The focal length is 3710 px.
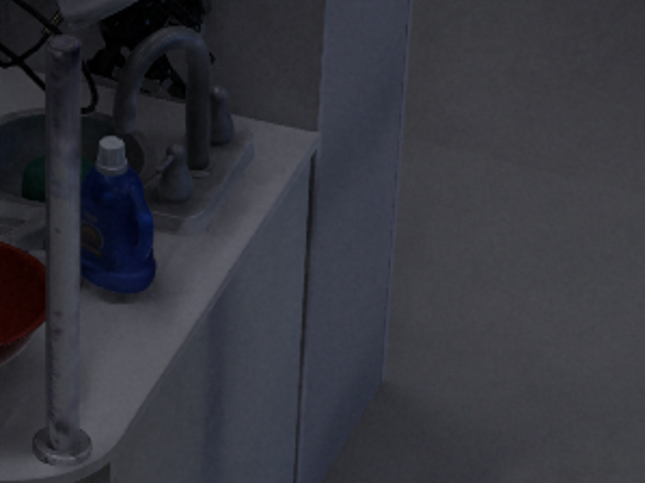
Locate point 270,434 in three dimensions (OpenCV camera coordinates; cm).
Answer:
(-4.6, 17.1, 329.2)

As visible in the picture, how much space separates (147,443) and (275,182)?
12.51 inches

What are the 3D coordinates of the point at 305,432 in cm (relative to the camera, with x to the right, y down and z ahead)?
(-1.6, 17.5, 340.4)

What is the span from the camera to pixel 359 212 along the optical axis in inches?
134.12

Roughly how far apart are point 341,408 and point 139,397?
670 millimetres

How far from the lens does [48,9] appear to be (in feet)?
10.60

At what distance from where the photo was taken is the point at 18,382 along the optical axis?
287.4 centimetres

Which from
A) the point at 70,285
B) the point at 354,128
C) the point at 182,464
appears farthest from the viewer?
the point at 354,128

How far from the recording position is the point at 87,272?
2977 millimetres

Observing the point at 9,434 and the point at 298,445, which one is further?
the point at 298,445

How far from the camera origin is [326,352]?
134.32 inches

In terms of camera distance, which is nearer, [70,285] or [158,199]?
[70,285]

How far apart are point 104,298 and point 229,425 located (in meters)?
0.23

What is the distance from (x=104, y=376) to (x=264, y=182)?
315 millimetres

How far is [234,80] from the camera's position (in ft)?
10.52

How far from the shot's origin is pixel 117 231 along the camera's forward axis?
9.669ft

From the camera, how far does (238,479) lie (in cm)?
321.5
